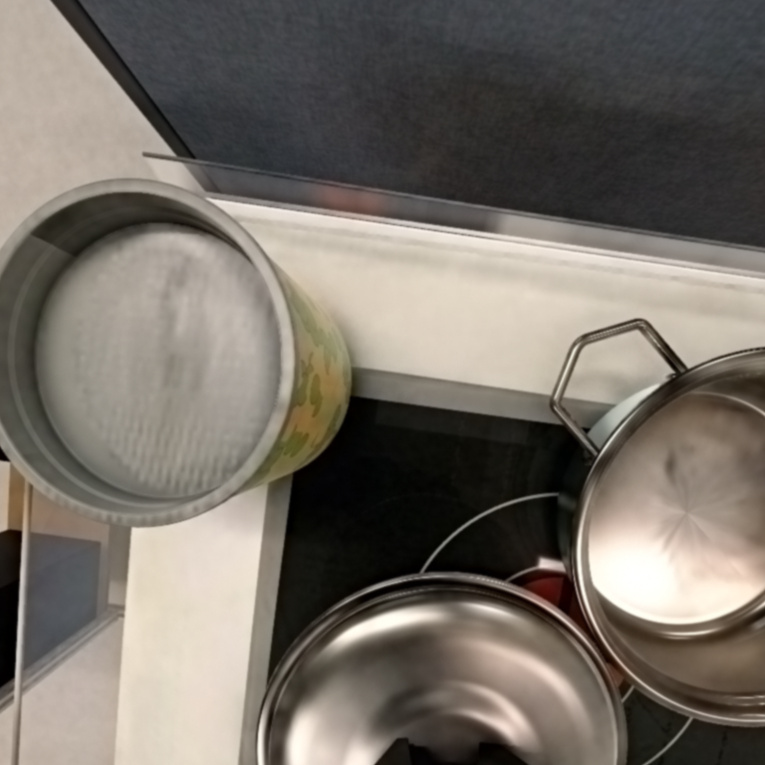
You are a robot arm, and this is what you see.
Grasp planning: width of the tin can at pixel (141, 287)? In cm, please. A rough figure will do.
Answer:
7 centimeters.
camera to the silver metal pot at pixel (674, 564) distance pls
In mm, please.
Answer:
138 millimeters.
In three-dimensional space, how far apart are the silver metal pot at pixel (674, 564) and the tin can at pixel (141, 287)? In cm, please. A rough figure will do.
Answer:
17 centimeters.
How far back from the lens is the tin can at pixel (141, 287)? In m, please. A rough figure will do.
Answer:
0.09 meters.
